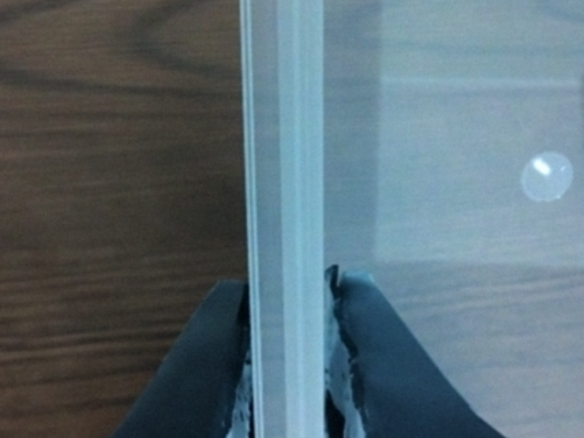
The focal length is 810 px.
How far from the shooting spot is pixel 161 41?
16.10 inches

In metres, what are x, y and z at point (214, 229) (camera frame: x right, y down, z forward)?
(-0.034, 0.005, 0.360)

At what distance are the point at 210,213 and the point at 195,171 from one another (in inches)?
0.92

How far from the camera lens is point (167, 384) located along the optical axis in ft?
0.23

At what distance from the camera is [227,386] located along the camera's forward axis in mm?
70

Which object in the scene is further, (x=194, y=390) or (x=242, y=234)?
(x=242, y=234)

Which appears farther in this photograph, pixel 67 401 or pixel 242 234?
pixel 242 234

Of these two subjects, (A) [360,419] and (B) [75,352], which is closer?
(A) [360,419]

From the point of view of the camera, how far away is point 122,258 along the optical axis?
345mm

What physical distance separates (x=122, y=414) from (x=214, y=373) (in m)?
0.26

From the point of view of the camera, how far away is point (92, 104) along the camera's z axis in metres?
0.38

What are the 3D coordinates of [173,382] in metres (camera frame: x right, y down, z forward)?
(-0.010, 0.014, 0.070)

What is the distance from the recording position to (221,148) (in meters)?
0.38

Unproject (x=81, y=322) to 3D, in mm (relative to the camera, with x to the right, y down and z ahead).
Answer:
(-85, 42, 328)

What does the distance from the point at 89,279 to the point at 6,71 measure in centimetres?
11.6

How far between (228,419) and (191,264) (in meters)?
0.29

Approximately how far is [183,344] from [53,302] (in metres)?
0.27

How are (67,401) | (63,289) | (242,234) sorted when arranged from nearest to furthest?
(67,401)
(63,289)
(242,234)

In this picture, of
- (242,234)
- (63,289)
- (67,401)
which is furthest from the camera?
(242,234)

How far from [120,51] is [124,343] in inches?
6.05

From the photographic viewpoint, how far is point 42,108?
14.80 inches

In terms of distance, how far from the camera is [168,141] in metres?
0.38

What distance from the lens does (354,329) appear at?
7.9 cm
